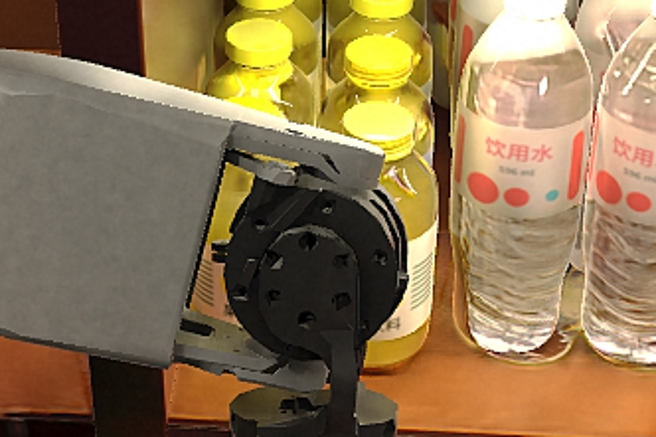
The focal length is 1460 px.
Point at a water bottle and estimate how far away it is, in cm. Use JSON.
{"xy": [536, 119], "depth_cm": 73.3}
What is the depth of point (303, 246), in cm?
50.4
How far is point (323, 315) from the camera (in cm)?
50.0
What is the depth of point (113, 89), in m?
0.51
